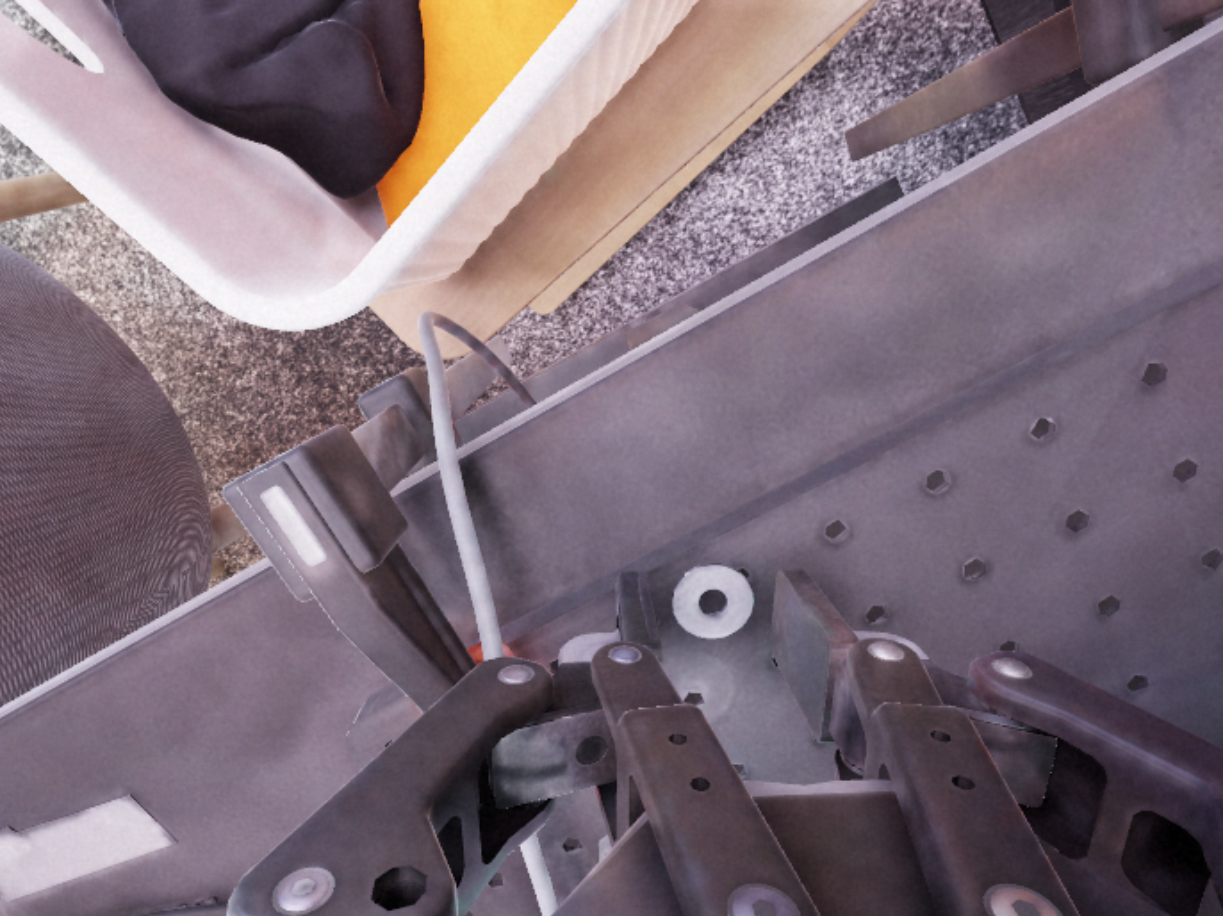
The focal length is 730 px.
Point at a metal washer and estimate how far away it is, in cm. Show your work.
Location: (740, 592)
Edges: (684, 628), (739, 574)
Span in pixels = √((739 − 684)² + (628 − 574)²) = 77 px
Physical span ≈ 1.9 cm
Depth = focal length × physical span ÷ span in pixels = 730 × 1.9 ÷ 77 = 18.0 cm
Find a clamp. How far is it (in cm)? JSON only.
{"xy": [314, 498], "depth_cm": 13.8}
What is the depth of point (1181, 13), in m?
0.177
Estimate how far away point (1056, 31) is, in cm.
21.9
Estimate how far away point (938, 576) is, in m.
0.177
